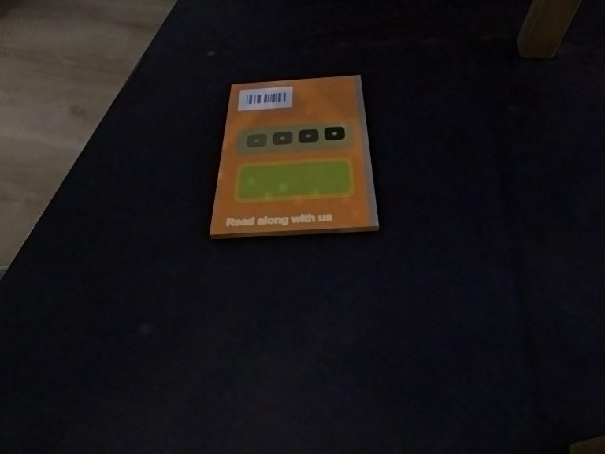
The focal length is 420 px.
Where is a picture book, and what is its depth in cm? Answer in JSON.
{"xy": [281, 139], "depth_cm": 40.1}
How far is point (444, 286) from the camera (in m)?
0.312
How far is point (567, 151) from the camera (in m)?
0.374
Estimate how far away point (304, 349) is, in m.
0.294
